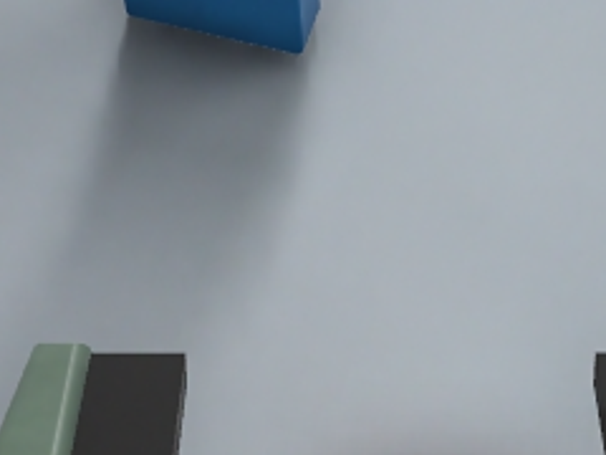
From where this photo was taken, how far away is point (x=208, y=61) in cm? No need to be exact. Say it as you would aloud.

twenty-five centimetres

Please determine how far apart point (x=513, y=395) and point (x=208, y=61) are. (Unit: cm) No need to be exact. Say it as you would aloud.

five centimetres

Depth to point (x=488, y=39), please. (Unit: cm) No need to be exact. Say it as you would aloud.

twenty-five centimetres

